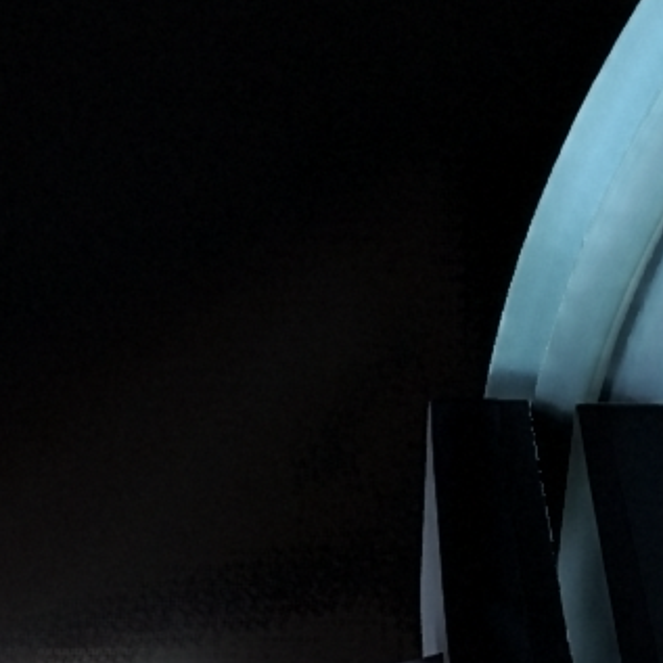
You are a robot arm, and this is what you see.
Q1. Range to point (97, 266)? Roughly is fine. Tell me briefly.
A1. Roughly 0.20m from the viewpoint.

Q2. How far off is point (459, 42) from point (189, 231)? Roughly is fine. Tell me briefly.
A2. Close to 0.04m.

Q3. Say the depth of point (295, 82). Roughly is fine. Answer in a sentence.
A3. It's roughly 0.17m from the lens.

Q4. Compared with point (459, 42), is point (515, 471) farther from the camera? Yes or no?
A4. no

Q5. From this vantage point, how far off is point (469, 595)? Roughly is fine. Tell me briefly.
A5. 0.10m or so.

